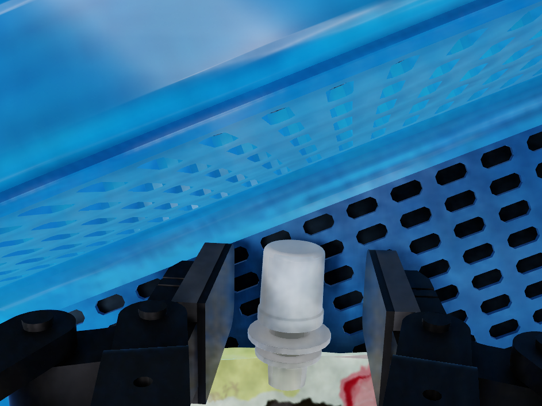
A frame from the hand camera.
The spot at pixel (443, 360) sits 99 mm from the camera.
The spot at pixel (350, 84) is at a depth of 74 mm.
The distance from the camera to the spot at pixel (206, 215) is 157 mm.
